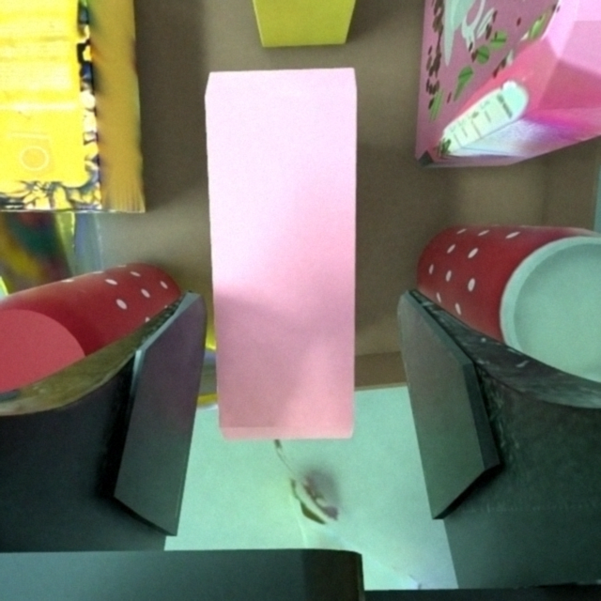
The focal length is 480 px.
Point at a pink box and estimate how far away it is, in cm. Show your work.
Pixel: (292, 159)
Edges: (280, 70), (286, 439)
Span in pixels = √((286 − 280)² + (439 − 70)²) = 369 px
True span ≈ 11.7 cm
Distance = focal length × true span ÷ span in pixels = 480 × 11.7 ÷ 369 = 15.2 cm
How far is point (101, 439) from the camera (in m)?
0.08
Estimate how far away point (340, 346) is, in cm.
15.4
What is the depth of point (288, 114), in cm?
14.2
